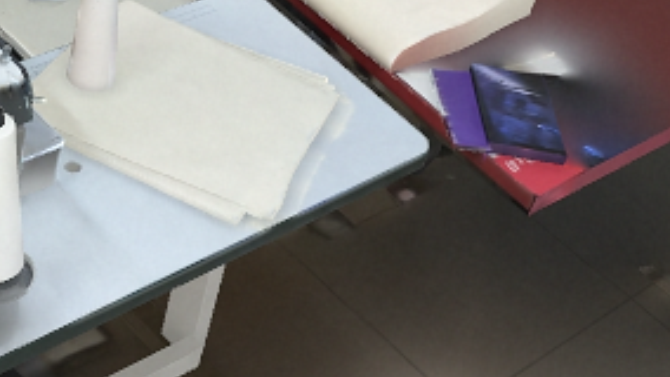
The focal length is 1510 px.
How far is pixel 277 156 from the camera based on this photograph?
250.5 cm

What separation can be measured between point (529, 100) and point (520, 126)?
0.086 m

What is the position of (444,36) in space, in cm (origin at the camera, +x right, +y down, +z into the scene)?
(20.3, -28.3, 281.3)

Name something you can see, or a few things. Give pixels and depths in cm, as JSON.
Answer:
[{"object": "cream fabric panel", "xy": [222, 109], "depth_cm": 256.2}]

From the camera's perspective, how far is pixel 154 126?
2488 mm

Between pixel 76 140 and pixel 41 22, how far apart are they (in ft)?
1.654

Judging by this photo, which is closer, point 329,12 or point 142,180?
point 142,180

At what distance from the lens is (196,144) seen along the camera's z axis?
2479 millimetres

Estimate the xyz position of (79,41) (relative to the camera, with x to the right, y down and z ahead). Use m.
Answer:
(-0.420, -0.242, 2.458)

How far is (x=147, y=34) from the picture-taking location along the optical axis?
2667 mm

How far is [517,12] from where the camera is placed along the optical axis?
117.53 inches

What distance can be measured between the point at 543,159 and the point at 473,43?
336mm

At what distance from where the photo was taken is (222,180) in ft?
7.973

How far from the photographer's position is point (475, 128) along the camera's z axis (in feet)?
8.850

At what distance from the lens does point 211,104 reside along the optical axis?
256.4 cm

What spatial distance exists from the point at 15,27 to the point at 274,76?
531 mm
